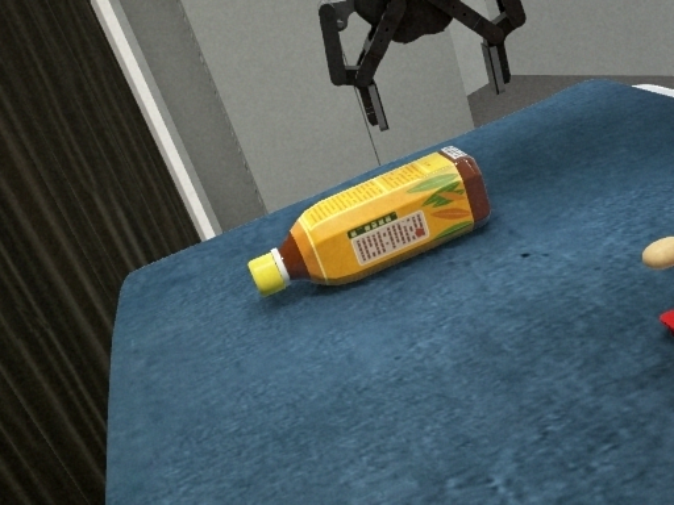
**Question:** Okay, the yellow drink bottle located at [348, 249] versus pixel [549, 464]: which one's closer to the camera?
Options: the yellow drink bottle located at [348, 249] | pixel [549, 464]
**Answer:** pixel [549, 464]

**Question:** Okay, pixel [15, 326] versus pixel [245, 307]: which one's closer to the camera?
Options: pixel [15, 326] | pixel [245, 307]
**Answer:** pixel [245, 307]

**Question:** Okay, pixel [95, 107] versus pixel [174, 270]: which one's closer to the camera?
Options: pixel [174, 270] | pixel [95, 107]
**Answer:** pixel [174, 270]

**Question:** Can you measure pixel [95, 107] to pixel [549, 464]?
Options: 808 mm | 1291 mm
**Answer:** 808 mm

